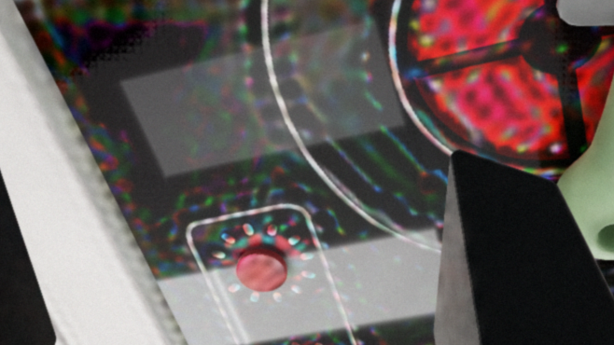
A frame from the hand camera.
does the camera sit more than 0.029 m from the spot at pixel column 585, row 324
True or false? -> True.
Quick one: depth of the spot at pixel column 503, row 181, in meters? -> 0.077 m.
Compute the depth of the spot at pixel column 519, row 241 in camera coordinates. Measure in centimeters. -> 7.1 cm.
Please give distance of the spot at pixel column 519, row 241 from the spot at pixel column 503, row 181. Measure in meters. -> 0.008 m.
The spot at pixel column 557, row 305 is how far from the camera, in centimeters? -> 6.5 cm.
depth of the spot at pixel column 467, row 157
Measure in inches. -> 3.1 in.
